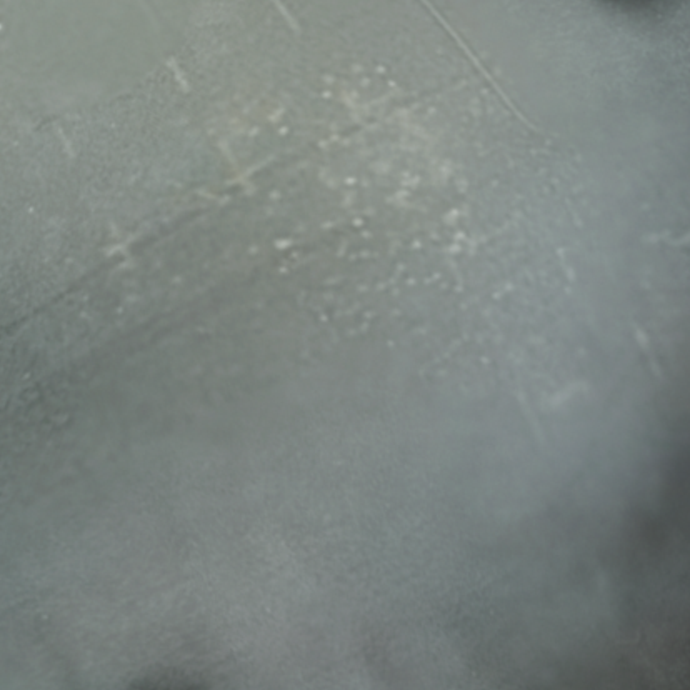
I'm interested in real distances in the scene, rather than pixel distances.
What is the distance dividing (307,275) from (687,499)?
0.418 ft

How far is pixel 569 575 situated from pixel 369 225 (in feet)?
0.371

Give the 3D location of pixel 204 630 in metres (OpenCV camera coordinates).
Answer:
(-0.039, 0.081, 0.198)

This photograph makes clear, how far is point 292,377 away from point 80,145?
0.098 meters

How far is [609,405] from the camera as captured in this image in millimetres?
207

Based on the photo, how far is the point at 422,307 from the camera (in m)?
0.210

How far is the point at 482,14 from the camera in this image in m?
0.223

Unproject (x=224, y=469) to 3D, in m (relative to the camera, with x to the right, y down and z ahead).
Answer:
(-0.034, 0.035, 0.204)

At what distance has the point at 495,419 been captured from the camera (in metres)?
0.206

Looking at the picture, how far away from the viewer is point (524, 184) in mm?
215

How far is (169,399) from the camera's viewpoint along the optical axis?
0.207 meters

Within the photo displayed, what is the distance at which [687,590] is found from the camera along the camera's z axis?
0.657ft

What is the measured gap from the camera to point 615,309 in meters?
0.211

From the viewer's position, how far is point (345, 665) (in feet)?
0.646

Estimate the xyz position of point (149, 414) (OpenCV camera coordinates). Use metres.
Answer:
(-0.056, 0.019, 0.206)
